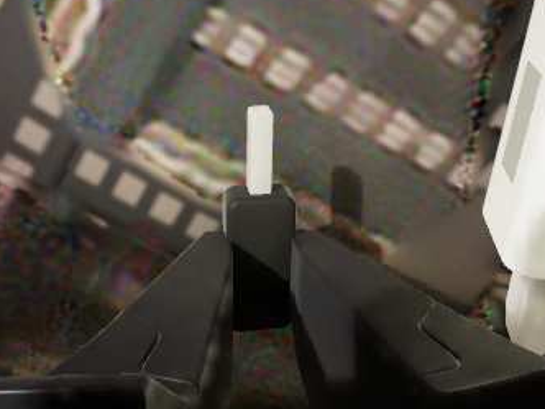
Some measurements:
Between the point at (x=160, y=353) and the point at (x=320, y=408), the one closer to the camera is the point at (x=160, y=353).
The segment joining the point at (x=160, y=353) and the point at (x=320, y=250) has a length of 3.8 centimeters.
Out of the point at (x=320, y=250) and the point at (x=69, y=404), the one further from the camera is the point at (x=320, y=250).
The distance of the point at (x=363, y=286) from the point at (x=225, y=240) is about 2.6 centimeters.
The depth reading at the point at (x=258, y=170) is 10.1 centimeters.
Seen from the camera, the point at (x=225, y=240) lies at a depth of 10.1 centimeters.
